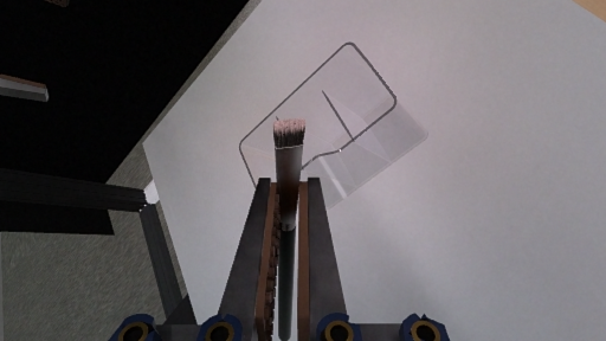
Euclidean distance pixel [24, 83] to the makeup brush located at [290, 152]	24.8 cm
depth to the makeup brush located at [290, 152]	11.3 cm
pixel [24, 83] farther than pixel [234, 281] by	16.1 cm
pixel [302, 205] camera range	11.5 cm
excess range of pixel [257, 213] relative to pixel [227, 295]	2.4 cm
pixel [326, 230] range from camera	10.5 cm
depth at pixel [253, 264]	9.4 cm
